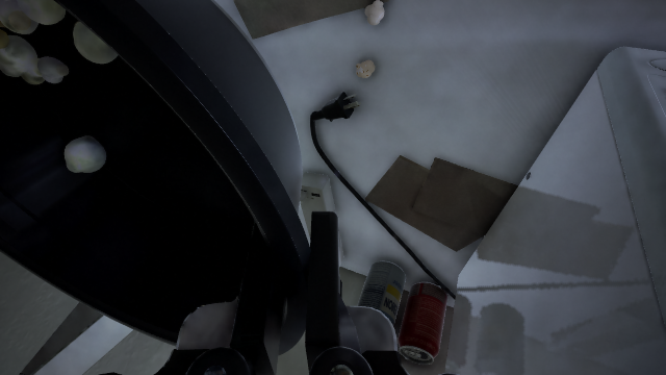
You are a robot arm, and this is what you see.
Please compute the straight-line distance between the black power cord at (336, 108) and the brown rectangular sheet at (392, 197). ~16.6 cm
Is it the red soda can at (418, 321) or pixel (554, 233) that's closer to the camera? pixel (554, 233)
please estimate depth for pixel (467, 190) ~48.0 cm
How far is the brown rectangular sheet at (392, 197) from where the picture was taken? ~53.9 cm
